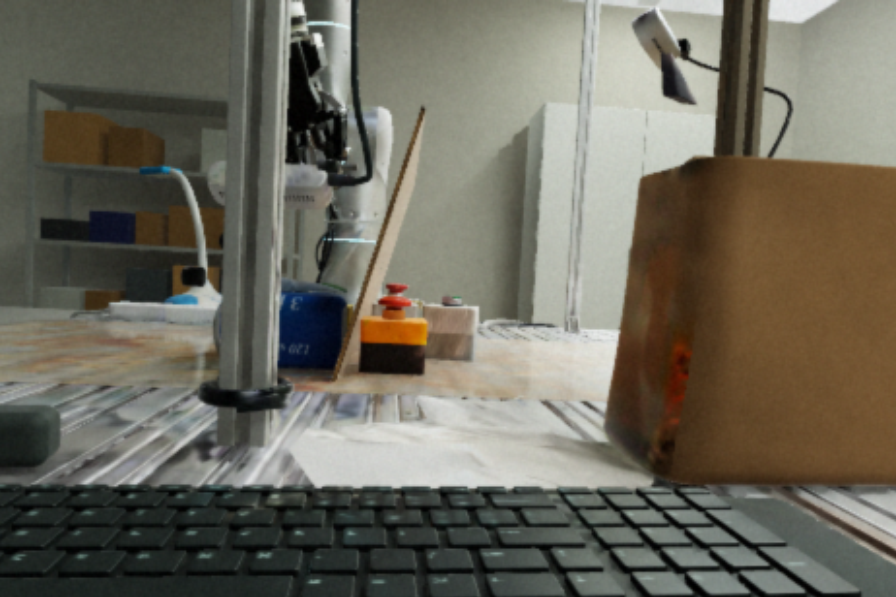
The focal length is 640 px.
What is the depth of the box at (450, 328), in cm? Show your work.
Real size: about 8.7 cm
Endpoints: (450, 297), (450, 360)
Apparent size = 360 - 297 = 63 px
Distance = focal length * real size / apparent size = 640 * 8.7 / 63 = 88.4 cm
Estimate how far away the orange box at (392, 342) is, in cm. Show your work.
Real size: about 9.1 cm
Endpoints: (391, 373), (395, 294)
Apparent size = sqrt((395 - 391)^2 + (373 - 294)^2) = 79 px
Distance = focal length * real size / apparent size = 640 * 9.1 / 79 = 73.7 cm
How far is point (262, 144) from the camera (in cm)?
39.3
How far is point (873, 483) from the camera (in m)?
0.382
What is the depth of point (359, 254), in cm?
126.0
